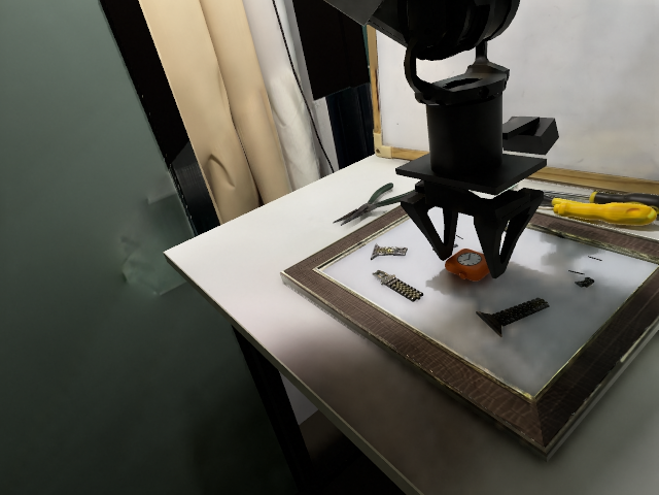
Can you tell how far the green handled pliers at <393, 200> is from the camera? Give it in cm. -> Depth: 56.0 cm.
What is the depth value of the watch band at <536, 303>? Give it in cm. -> About 34.7 cm from the camera.
i need the depth for the orange watch at <460, 263>
Give it in cm. -> Estimated at 40.2 cm.
For this image, determine the depth of the yellow screwdriver at <608, 213>. Give it in cm. -> Somewhere near 43.0 cm.
